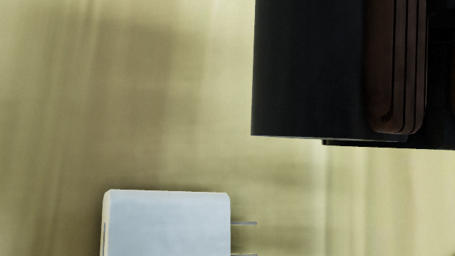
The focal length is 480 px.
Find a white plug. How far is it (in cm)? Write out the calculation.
Pixel: (169, 224)
Opposite edges: (100, 241), (230, 241)
Apparent size = 230 - 100 = 130 px
True size ~ 4.8 cm
Depth = focal length * true size / apparent size = 480 * 4.8 / 130 = 17.7 cm
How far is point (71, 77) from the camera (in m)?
0.20
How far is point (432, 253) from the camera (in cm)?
24.2
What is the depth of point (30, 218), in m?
0.18
